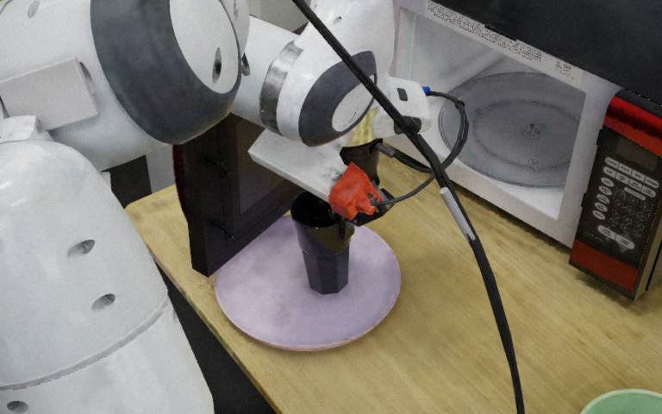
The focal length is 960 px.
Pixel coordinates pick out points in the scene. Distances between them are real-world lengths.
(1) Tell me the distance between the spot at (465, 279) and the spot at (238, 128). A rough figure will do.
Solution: 0.4 m
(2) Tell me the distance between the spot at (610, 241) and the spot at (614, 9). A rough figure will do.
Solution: 0.3 m
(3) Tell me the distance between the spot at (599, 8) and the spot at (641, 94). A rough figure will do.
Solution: 0.2 m
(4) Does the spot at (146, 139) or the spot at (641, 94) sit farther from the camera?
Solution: the spot at (641, 94)
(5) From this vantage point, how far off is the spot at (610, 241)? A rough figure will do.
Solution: 1.2 m
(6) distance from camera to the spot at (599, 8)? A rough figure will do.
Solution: 1.3 m
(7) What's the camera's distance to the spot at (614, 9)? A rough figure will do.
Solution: 1.3 m
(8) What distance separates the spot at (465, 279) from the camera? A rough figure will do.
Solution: 1.3 m
